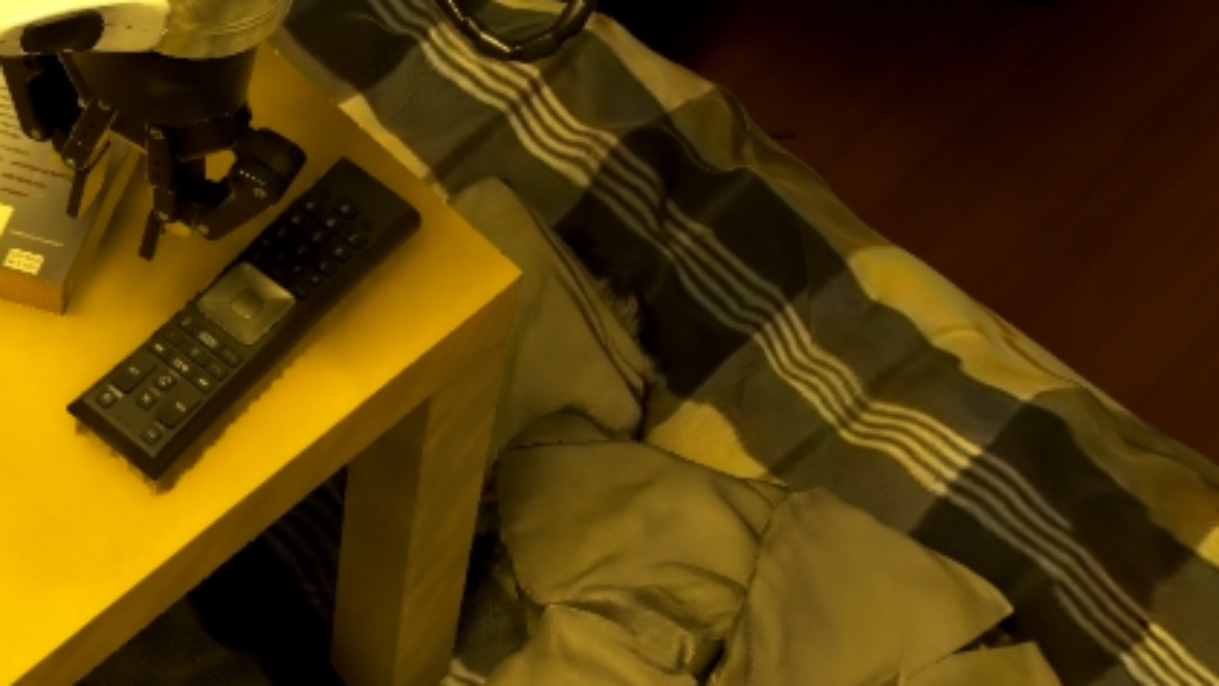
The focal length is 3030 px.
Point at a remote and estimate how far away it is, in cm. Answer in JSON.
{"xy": [178, 395], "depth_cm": 132.1}
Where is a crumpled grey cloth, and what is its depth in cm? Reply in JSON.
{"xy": [647, 670], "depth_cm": 164.1}
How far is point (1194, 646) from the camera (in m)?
1.75
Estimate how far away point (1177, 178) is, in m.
2.72
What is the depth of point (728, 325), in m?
1.84
